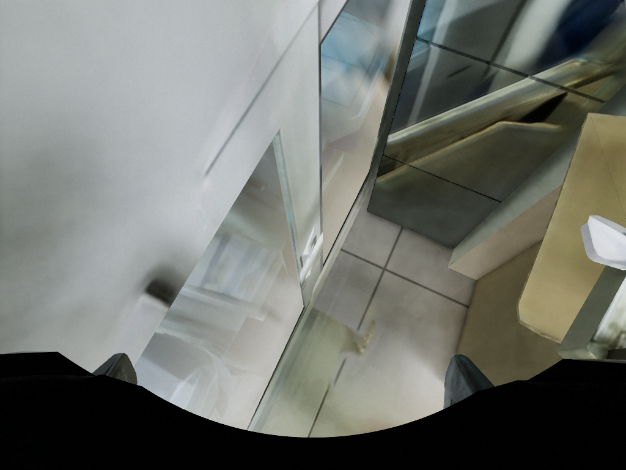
Need depth of the point at 159,229 from the camera. Roughly is fine.
0.18 metres
How far are the gripper fingertips from the point at 33,175? Roughly is fine.
0.09 metres
Does the end effector need a leftward or rightward shift to align with the point at 159,229?
Left
How far does the point at 243,5 sit from the gripper fingertips? Roughly is fine.
0.15 metres
